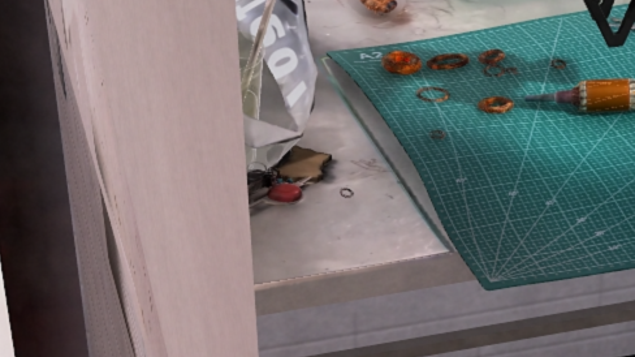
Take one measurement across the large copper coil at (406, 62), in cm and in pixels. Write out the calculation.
Physical size ≈ 4.0 cm
Endpoints: (382, 62), (421, 62)
Apparent size = 421 - 382 = 39 px
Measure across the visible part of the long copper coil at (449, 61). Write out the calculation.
Physical size ≈ 4.7 cm
Endpoints: (425, 64), (469, 59)
Apparent size = sqrt((469 - 425)^2 + (64 - 59)^2) = 44 px
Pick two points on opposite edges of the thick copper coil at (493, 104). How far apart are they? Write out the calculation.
Physical size ≈ 3.6 cm
Endpoints: (477, 104), (513, 104)
Apparent size = 513 - 477 = 36 px
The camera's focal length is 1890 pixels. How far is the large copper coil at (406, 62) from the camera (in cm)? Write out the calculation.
Depth = focal length * physical size / apparent size = 1890 * 4.0 / 39 = 193.8 cm
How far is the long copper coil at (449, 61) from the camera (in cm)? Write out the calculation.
Depth = focal length * physical size / apparent size = 1890 * 4.7 / 44 = 201.9 cm
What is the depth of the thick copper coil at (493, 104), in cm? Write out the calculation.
Depth = focal length * physical size / apparent size = 1890 * 3.6 / 36 = 189.0 cm
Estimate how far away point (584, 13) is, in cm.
207.7
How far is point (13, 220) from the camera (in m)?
2.380
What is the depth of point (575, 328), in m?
2.521
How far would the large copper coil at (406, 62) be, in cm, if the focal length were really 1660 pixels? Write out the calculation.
Depth = focal length * physical size / apparent size = 1660 * 4.0 / 39 = 170.3 cm
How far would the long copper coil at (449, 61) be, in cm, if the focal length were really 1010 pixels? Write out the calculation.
Depth = focal length * physical size / apparent size = 1010 * 4.7 / 44 = 107.9 cm
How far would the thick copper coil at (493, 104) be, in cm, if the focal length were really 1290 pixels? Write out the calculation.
Depth = focal length * physical size / apparent size = 1290 * 3.6 / 36 = 129.0 cm
